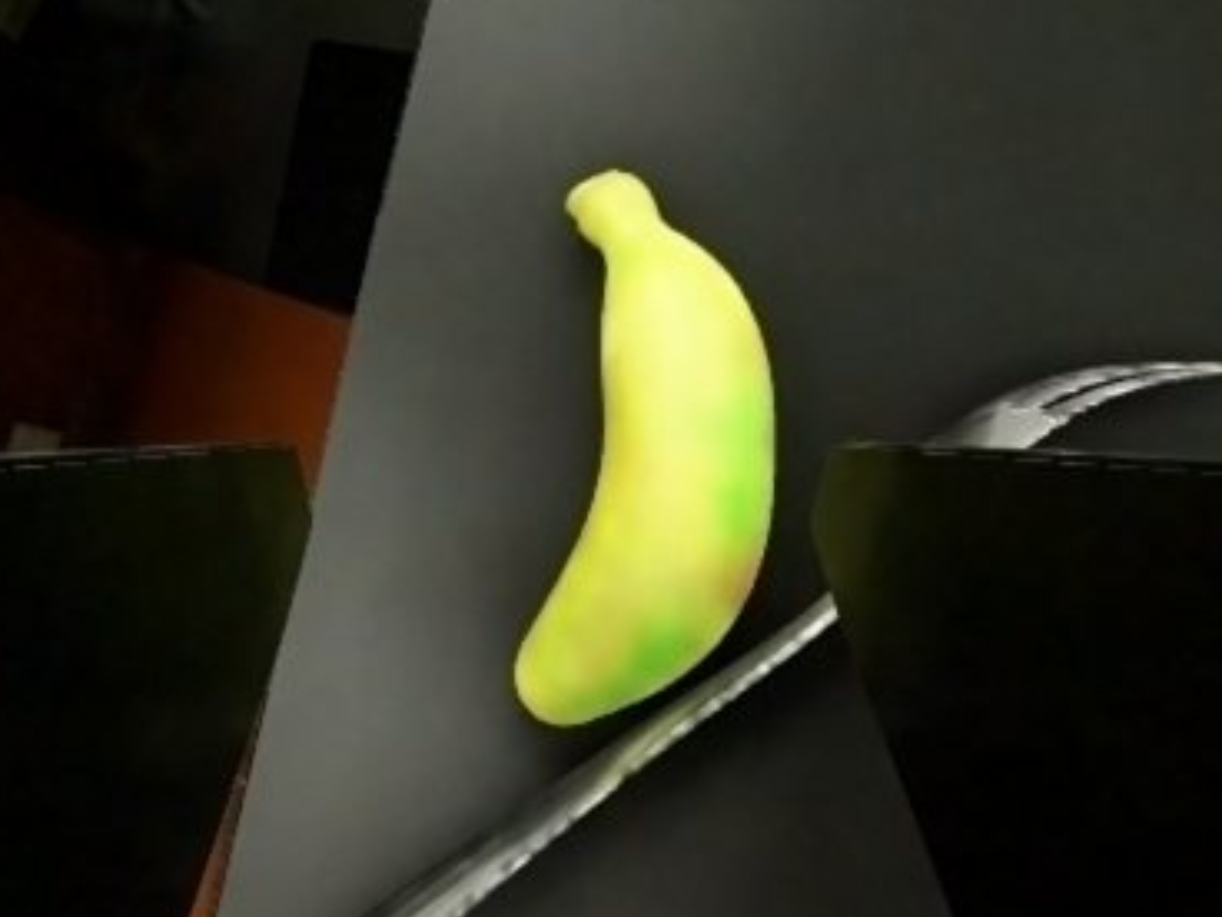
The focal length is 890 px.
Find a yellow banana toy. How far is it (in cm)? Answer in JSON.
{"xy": [685, 573], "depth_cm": 13.2}
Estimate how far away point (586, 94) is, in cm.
18.0
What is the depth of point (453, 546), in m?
0.161
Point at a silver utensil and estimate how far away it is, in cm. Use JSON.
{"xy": [499, 858], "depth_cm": 13.5}
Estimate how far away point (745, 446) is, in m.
0.137
